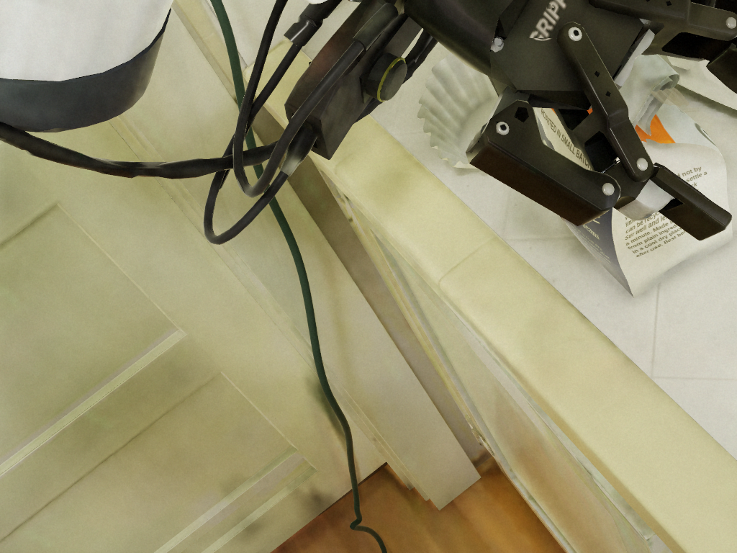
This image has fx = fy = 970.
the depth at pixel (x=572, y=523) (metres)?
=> ~1.09 m.
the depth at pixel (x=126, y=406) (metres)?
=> ~1.27 m.
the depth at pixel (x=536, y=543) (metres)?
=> ~1.49 m.
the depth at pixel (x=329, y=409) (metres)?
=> ~1.50 m.
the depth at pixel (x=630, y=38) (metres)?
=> ~0.39 m.
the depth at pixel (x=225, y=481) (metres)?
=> ~1.49 m.
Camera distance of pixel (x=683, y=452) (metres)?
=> ~0.55 m.
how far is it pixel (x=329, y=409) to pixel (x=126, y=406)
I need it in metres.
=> ~0.35 m.
